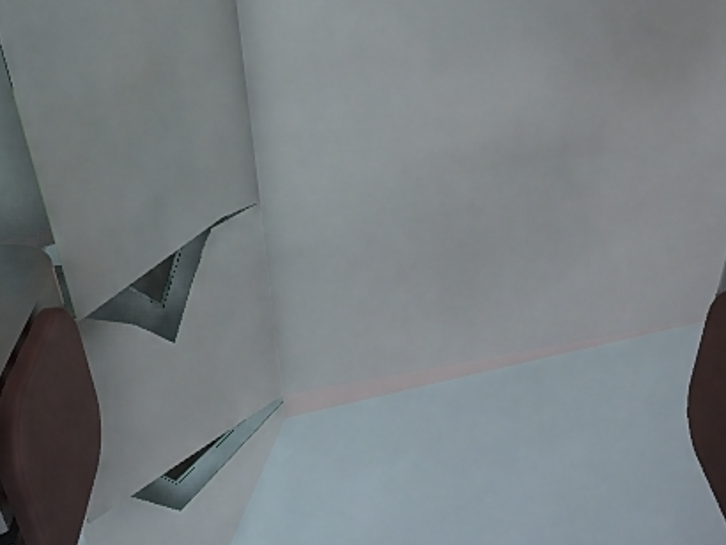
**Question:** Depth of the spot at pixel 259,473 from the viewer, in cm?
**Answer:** 20.1

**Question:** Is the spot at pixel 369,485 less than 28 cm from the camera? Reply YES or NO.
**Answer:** YES

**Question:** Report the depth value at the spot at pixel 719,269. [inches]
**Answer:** 8.1

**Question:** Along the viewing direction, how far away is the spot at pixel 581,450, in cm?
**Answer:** 22.3

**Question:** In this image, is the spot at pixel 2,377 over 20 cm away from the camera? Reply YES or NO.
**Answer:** NO

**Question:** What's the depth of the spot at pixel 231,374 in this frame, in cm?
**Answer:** 17.5

